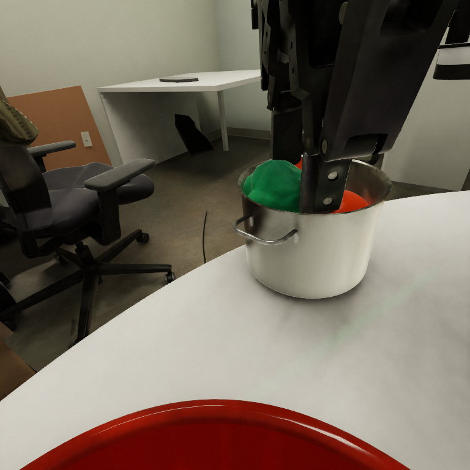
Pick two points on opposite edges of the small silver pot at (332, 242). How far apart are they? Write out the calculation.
True size ~ 8.1 cm
Edges: (238, 218), (375, 233)
Size in pixels = sqrt((375 - 238)**2 + (233 - 218)**2) = 138 px
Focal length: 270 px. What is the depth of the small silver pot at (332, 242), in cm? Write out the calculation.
Distance = focal length * true size / size in pixels = 270 * 8.1 / 138 = 15.8 cm
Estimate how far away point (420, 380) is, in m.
0.129
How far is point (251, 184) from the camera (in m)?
0.171
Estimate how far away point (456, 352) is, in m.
0.139
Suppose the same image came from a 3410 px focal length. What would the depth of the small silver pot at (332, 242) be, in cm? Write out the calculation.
Distance = focal length * true size / size in pixels = 3410 * 8.1 / 138 = 200.2 cm
